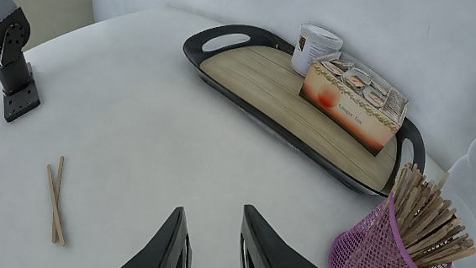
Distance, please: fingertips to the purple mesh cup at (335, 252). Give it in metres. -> 0.176
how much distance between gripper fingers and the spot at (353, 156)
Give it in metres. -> 0.280
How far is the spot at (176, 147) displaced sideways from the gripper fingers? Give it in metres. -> left: 0.039
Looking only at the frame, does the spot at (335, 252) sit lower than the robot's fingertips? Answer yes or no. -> yes
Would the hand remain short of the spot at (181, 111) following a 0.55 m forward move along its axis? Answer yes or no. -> no
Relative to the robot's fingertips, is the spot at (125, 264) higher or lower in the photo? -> lower
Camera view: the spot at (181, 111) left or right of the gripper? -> left
